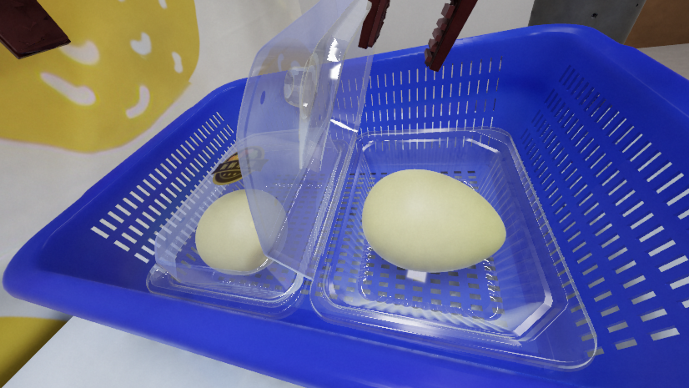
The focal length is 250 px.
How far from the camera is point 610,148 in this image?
0.15 m

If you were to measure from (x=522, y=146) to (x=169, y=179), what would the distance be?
313mm

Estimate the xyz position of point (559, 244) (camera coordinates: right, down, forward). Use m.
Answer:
(0.130, 0.031, 0.168)

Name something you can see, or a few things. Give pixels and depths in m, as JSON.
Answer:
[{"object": "pale yellow fruit", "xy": [431, 218], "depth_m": 0.150}, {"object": "blue plastic basket", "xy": [359, 370], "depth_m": 0.069}]

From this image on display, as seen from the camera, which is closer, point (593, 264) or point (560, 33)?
point (593, 264)

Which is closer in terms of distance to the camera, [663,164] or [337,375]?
[337,375]

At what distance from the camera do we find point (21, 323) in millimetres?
199

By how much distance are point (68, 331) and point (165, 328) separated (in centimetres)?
25.1

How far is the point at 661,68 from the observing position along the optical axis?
140 mm

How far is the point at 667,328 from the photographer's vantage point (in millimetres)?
107

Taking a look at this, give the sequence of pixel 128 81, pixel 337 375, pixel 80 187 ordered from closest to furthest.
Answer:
pixel 337 375 < pixel 80 187 < pixel 128 81

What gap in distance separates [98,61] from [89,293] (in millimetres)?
243

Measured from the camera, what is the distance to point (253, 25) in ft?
1.36

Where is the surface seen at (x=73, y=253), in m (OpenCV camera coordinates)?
(-0.181, 0.039, 0.150)

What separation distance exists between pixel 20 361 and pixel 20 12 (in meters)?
0.30

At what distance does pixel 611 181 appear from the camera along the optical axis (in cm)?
14.2

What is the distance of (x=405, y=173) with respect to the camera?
17.3 cm

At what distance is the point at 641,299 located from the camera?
0.17 meters
